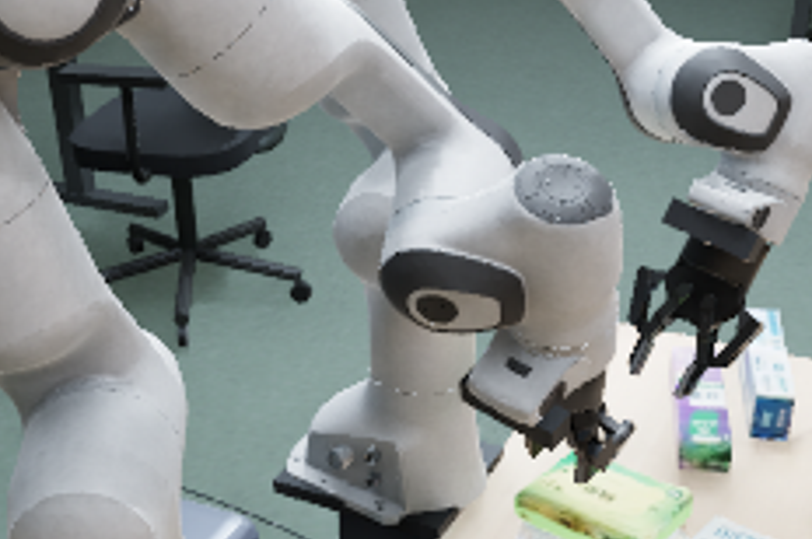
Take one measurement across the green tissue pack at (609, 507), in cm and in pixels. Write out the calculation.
Actual size ≈ 14.3 cm
Edge pixels: (538, 476), (671, 535)
Size in pixels = √((671 - 538)² + (535 - 476)²) = 145 px
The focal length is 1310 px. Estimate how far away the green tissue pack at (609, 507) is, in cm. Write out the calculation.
Depth = focal length × actual size / size in pixels = 1310 × 14.3 / 145 = 129.2 cm
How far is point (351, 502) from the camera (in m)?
1.404
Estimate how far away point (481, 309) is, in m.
0.960
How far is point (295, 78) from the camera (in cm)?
83.5
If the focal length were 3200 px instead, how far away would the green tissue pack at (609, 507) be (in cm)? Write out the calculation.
Depth = focal length × actual size / size in pixels = 3200 × 14.3 / 145 = 315.6 cm
